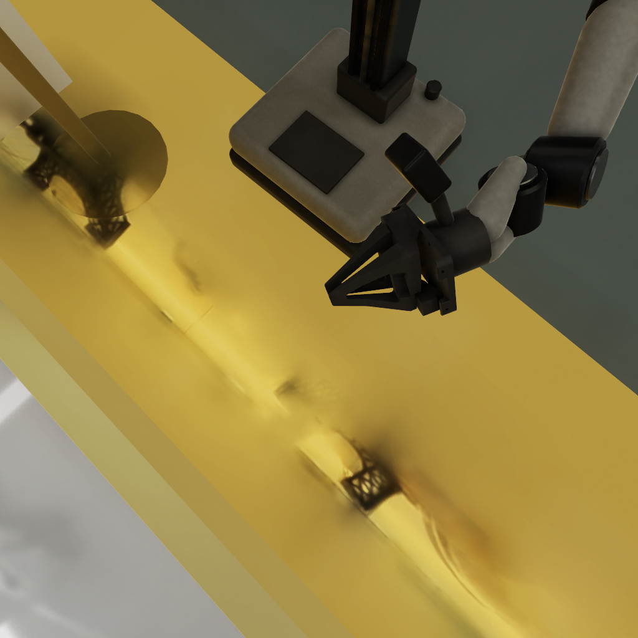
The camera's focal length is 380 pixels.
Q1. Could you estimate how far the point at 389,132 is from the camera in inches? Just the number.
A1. 38.7

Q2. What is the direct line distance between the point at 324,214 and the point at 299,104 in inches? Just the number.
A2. 12.3

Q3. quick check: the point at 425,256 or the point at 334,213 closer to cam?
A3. point at 425,256

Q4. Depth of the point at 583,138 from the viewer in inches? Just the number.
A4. 13.8

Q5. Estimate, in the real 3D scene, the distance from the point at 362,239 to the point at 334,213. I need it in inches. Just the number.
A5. 3.8

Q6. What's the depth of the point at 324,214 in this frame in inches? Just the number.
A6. 37.9

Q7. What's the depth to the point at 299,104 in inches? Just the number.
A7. 39.6

